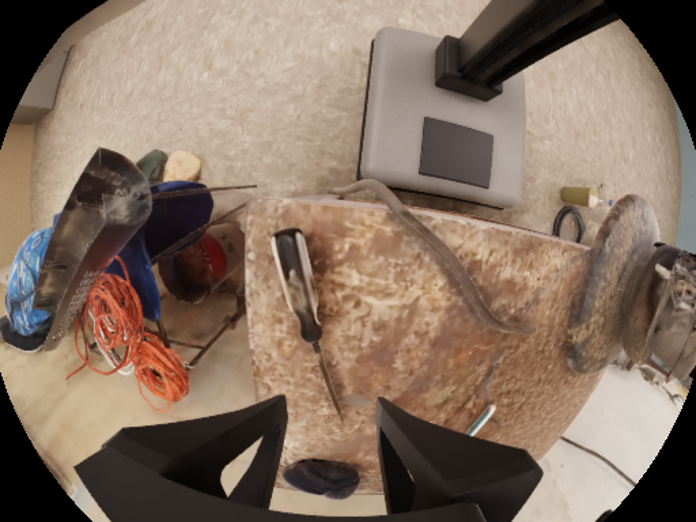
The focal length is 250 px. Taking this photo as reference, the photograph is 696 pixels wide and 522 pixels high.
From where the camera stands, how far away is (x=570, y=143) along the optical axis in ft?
2.299

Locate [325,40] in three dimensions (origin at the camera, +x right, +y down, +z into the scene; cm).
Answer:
(-7.7, -75.6, 62.5)

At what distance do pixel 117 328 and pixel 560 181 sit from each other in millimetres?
1393

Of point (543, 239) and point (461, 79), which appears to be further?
point (461, 79)

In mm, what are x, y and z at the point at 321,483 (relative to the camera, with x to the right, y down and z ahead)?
(-26, 214, 175)

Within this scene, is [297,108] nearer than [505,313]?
No

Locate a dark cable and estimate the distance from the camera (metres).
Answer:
(472,292), 0.141 metres

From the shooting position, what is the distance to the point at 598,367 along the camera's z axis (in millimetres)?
163

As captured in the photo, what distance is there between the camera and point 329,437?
187 millimetres

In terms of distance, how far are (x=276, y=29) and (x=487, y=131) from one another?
795 mm

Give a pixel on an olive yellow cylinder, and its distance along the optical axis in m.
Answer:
[577, 192], 0.662 m

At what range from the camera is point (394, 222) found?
13.8 centimetres

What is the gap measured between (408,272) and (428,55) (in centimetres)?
65.7

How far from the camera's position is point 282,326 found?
15.5cm

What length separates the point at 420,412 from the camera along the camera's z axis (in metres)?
0.179

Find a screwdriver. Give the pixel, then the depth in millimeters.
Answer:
(294, 252), 124 millimeters

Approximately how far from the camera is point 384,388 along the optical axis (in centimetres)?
17.0

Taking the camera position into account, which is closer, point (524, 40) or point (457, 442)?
point (457, 442)

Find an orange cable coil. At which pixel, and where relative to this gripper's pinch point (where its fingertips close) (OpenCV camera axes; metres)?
[151, 351], offset (-0.310, 0.081, 0.203)

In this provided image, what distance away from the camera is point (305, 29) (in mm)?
609

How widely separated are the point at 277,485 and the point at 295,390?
20.3cm
